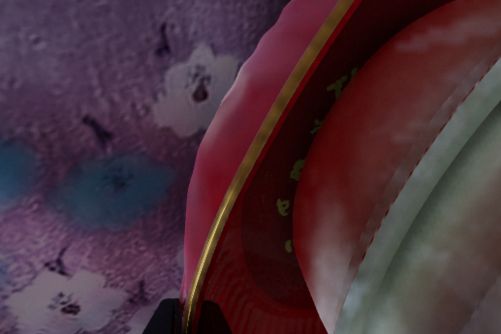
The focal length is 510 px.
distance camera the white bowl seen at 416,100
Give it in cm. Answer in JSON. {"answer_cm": 9.8}
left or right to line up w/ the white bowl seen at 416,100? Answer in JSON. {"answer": "right"}
